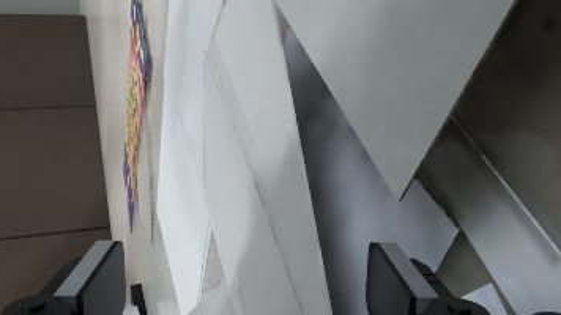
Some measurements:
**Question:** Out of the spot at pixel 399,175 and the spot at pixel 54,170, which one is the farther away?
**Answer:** spot at pixel 54,170

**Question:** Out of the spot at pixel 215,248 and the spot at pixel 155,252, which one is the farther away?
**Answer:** spot at pixel 155,252

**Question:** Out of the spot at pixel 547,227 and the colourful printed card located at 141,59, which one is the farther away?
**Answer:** colourful printed card located at 141,59

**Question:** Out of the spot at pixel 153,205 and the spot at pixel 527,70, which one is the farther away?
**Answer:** spot at pixel 153,205

